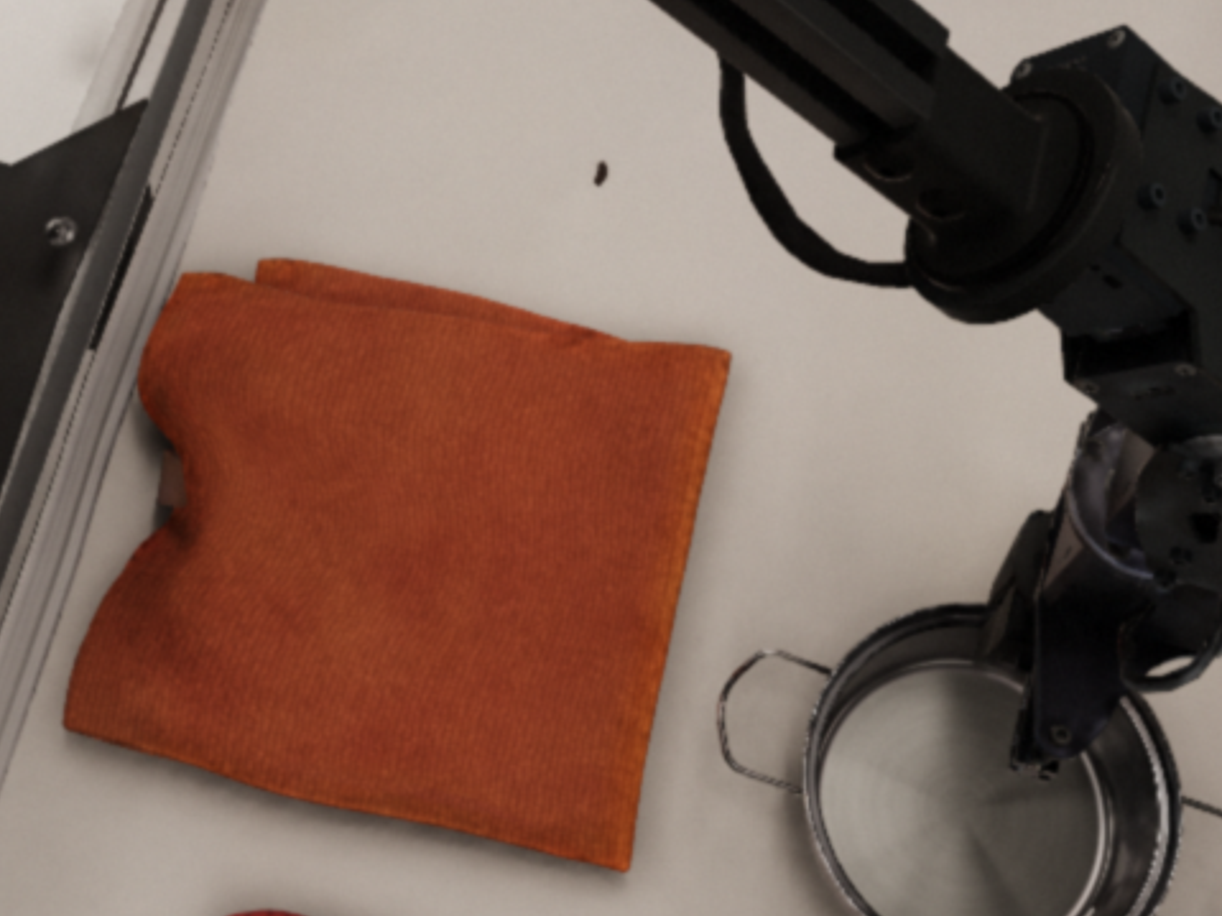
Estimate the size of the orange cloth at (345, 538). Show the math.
True size ≈ 14.7 cm
Edge pixels: (156, 497), (675, 611)
Apparent size = √((675 − 156)² + (611 − 497)²) = 531 px
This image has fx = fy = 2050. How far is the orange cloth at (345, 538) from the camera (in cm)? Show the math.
Distance from the camera = focal length × true size / apparent size = 2050 × 14.7 / 531 = 56.8 cm
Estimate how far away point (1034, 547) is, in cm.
51.4
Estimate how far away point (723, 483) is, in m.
0.595
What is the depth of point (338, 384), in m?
0.585
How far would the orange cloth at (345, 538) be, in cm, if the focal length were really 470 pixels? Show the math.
Distance from the camera = focal length × true size / apparent size = 470 × 14.7 / 531 = 13.0 cm
